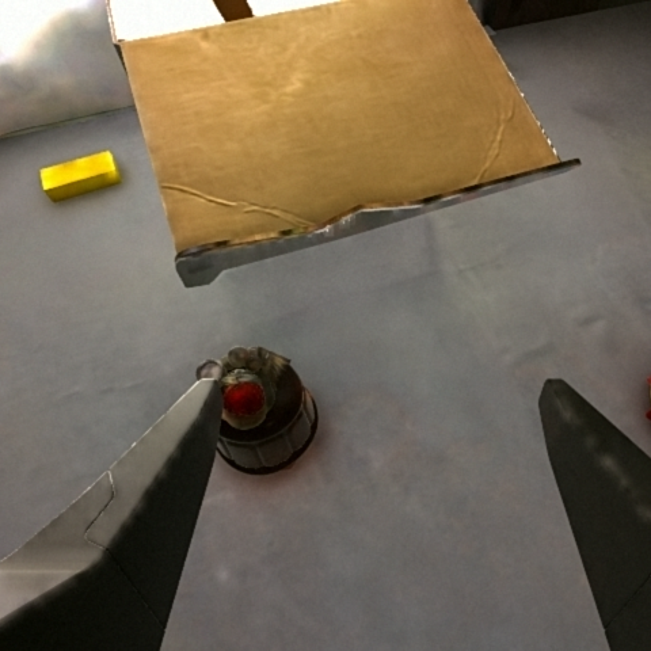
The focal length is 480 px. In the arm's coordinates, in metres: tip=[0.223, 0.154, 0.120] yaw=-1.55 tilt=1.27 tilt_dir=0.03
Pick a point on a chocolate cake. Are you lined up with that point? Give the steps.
Chocolate cake: pixel (271, 402)
Spot straight below the gripper: (377, 519)
Error right in the image ≈ -0.052 m
Error up in the image ≈ 0.041 m
Image right, in the arm's axes = (cos(yaw), sin(yaw)) = (cos(-1.55), sin(-1.55)) = (0.021, -1.000)
Image up, in the arm's axes = (-sin(yaw), cos(yaw)) = (1.000, 0.021)
Move = error right × image right + error up × image up = -0.052 × (0.021, -1.000) + 0.041 × (1.000, 0.021) = (0.040, 0.053) m
Goal = tip + move = (0.223, 0.154) + (0.040, 0.053) = (0.263, 0.207) m
Distance to move = √(0.040² + 0.053²) = 0.066 m
Lined up (within 0.02 m)? 0.066 ≥ 0.02, so no
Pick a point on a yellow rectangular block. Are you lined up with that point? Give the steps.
Yellow rectangular block: pixel (95, 179)
Spot straight below the gripper: (377, 519)
Error right in the image ≈ -0.241 m
Error up in the image ≈ 0.275 m
Image right, in the arm's axes = (cos(yaw), sin(yaw)) = (cos(-1.55), sin(-1.55)) = (0.021, -1.000)
Image up, in the arm's axes = (-sin(yaw), cos(yaw)) = (1.000, 0.021)
Move = error right × image right + error up × image up = -0.241 × (0.021, -1.000) + 0.275 × (1.000, 0.021) = (0.270, 0.247) m
Goal = tip + move = (0.223, 0.154) + (0.270, 0.247) = (0.493, 0.401) m
Distance to move = √(0.270² + 0.247²) = 0.366 m
Lined up (within 0.02 m)? 0.366 ≥ 0.02, so no
